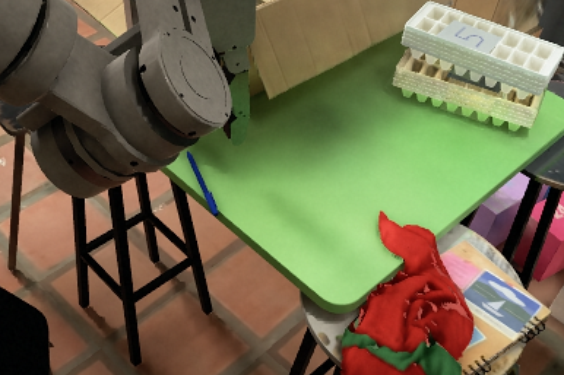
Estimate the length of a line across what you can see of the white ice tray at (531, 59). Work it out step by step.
Actual span: about 9.8 cm
Opposite edges: (497, 43), (556, 64)
Span in the image = sqrt((556 - 497)^2 + (64 - 43)^2) = 63 px
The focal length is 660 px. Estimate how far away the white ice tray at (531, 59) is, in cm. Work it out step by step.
Distance = focal length * actual span / span in the image = 660 * 9.8 / 63 = 102.7 cm
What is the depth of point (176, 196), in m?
1.35
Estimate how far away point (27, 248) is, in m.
1.77
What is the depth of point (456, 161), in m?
1.06
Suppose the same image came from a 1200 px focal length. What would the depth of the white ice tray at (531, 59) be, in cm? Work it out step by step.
Distance = focal length * actual span / span in the image = 1200 * 9.8 / 63 = 186.7 cm
